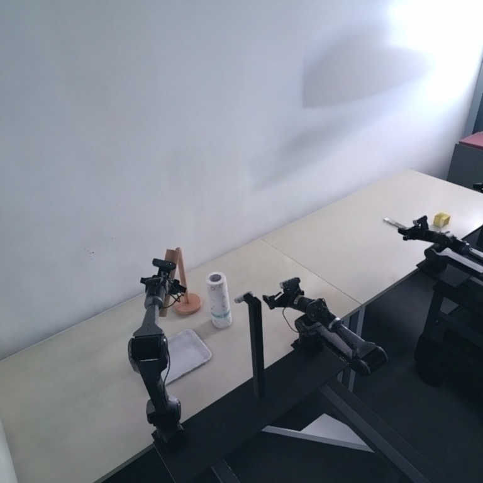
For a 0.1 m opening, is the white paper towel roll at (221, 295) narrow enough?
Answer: Yes.
